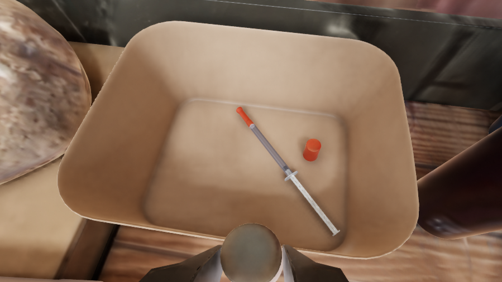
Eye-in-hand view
[INFO] remaining end effector advance to the orange plunger cap @ column 314, row 147: 7 in
[INFO] sideways move to the orange plunger cap @ column 314, row 147: right by 2 in
[INFO] the syringe along-axis offset from the gripper tips: 7 in
